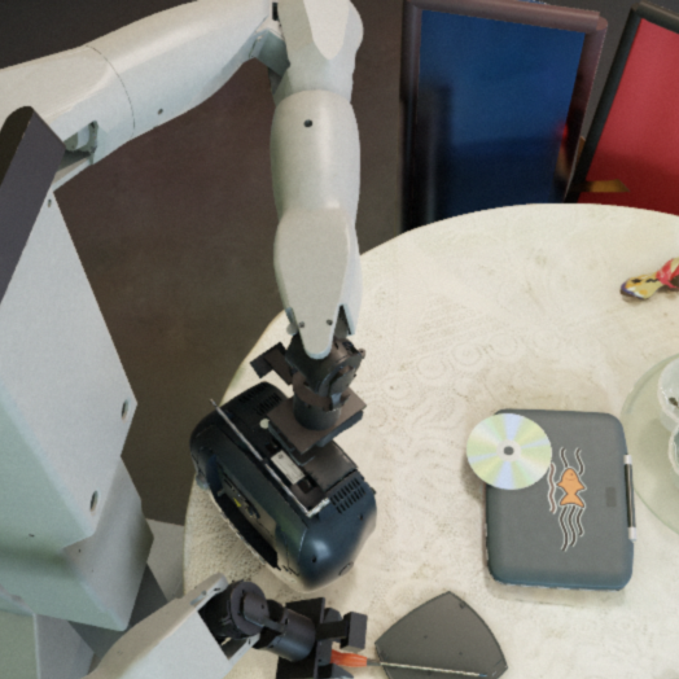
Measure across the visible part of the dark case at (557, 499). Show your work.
True size ≈ 20.3 cm
Endpoints: (486, 497), (634, 502)
Size in the image = sqrt((634 - 486)^2 + (502 - 497)^2) = 148 px
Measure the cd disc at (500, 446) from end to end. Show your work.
True size ≈ 11.9 cm
Endpoints: (471, 432), (546, 470)
Size in the image = sqrt((546 - 471)^2 + (470 - 432)^2) = 84 px
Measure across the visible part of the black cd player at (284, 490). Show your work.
True size ≈ 27.2 cm
Endpoints: (210, 412), (353, 562)
Size in the image = sqrt((353 - 210)^2 + (562 - 412)^2) = 207 px
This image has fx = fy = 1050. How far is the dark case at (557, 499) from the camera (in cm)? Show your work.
Distance from the camera = focal length * true size / size in the image = 1050 * 20.3 / 148 = 144.0 cm
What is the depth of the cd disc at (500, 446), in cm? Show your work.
Distance from the camera = focal length * true size / size in the image = 1050 * 11.9 / 84 = 148.8 cm
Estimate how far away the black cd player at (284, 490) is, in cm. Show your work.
Distance from the camera = focal length * true size / size in the image = 1050 * 27.2 / 207 = 138.0 cm
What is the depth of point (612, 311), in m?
1.654
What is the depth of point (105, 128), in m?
1.130
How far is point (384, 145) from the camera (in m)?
2.934
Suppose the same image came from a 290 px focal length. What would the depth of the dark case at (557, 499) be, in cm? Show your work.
Distance from the camera = focal length * true size / size in the image = 290 * 20.3 / 148 = 39.8 cm
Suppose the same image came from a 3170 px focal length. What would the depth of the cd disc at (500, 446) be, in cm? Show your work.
Distance from the camera = focal length * true size / size in the image = 3170 * 11.9 / 84 = 449.1 cm
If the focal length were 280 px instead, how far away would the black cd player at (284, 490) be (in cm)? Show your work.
Distance from the camera = focal length * true size / size in the image = 280 * 27.2 / 207 = 36.8 cm
